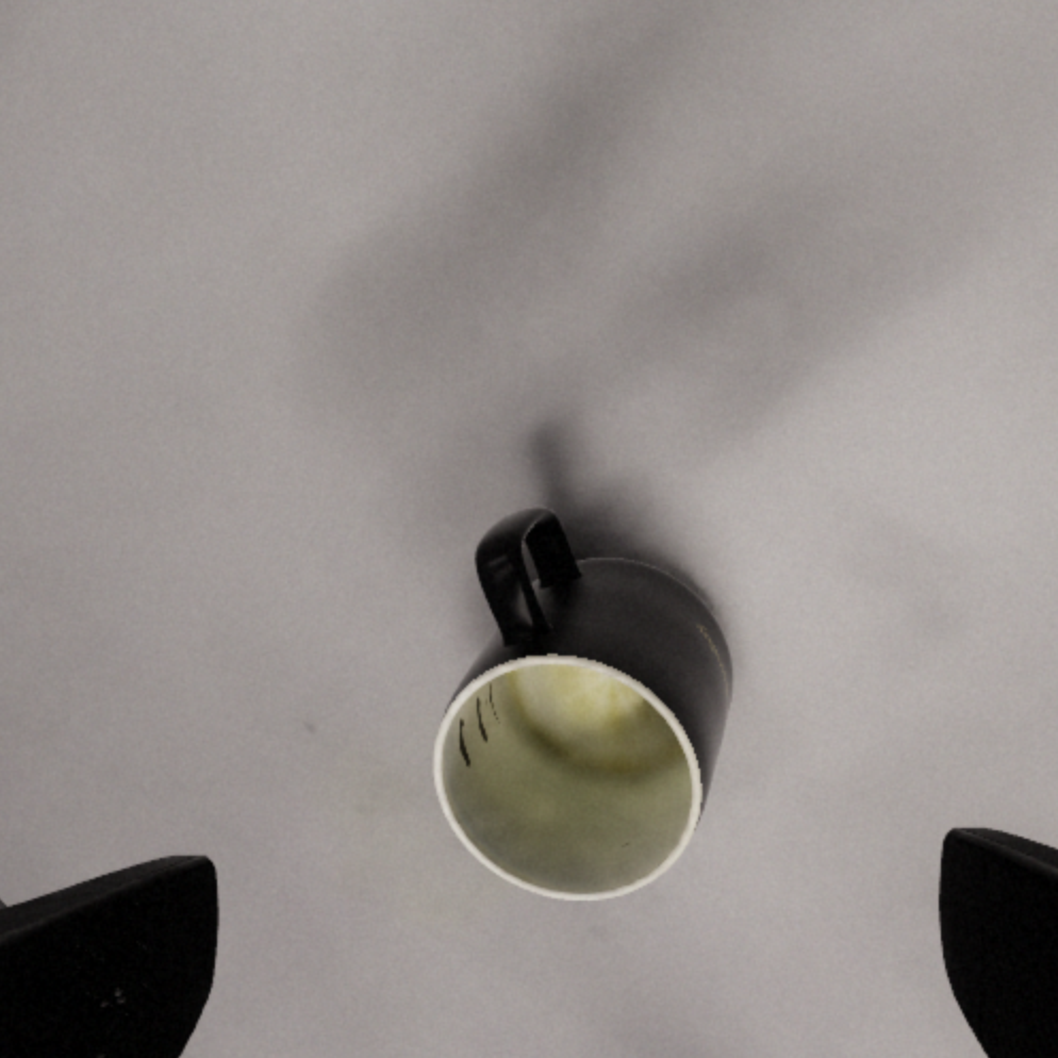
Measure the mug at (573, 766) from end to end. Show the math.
Real size ≈ 11.6 cm
Opposite edges: (546, 895), (618, 558)
Apparent size = √((618 − 546)² + (895 − 558)²) = 345 px
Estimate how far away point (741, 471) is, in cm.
30.1
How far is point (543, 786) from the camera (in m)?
0.313
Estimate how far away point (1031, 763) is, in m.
0.313
